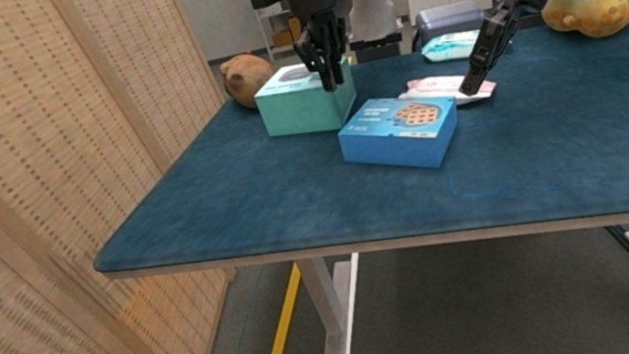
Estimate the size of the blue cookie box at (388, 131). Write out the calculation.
True size ≈ 18.6 cm
Opposite edges: (340, 131), (453, 131)
Size in pixels = 453 − 340 = 113 px
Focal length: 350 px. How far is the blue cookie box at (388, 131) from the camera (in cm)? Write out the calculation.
Distance from the camera = focal length × true size / size in pixels = 350 × 18.6 / 113 = 57.6 cm
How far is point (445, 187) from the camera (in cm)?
48.0
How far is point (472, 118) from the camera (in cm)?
61.4
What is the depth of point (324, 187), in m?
0.55
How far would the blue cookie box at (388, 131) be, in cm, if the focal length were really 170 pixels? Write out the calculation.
Distance from the camera = focal length × true size / size in pixels = 170 × 18.6 / 113 = 28.0 cm
